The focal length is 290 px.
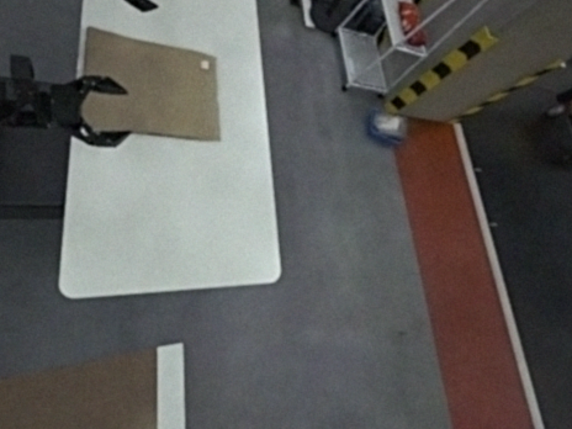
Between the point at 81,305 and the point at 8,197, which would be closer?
the point at 8,197

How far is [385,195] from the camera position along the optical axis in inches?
91.85

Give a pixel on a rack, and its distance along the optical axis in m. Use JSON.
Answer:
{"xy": [355, 61], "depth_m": 2.443}

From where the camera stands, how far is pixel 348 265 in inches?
79.38

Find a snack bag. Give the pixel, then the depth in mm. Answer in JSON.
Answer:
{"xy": [406, 11], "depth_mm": 2095}

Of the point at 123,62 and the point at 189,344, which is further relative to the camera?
the point at 189,344

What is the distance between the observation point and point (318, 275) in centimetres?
189.4

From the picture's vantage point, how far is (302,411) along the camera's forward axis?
163.4 cm

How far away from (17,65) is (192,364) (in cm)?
143.3

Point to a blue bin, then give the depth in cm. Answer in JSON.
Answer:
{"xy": [388, 133], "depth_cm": 238.8}

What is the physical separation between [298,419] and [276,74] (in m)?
2.240

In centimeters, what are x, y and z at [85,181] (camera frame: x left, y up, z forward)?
(54.4, 9.0, 71.6)

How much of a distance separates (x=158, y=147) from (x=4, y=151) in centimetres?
75.9

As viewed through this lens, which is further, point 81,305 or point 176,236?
point 81,305

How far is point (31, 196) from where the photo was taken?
1017mm

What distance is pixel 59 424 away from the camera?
44.25 inches

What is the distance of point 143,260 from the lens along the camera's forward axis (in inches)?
28.98

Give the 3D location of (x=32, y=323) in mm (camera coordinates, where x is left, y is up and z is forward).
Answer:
(1141, -491, 1158)

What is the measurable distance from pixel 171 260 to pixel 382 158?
2.053 metres

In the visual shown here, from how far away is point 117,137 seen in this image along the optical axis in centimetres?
57.6
